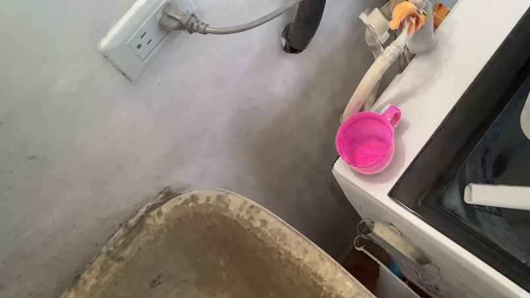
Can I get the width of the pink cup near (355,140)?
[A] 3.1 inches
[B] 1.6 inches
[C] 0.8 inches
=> [A]
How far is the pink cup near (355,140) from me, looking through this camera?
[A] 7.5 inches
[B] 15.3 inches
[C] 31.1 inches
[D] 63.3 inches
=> [C]
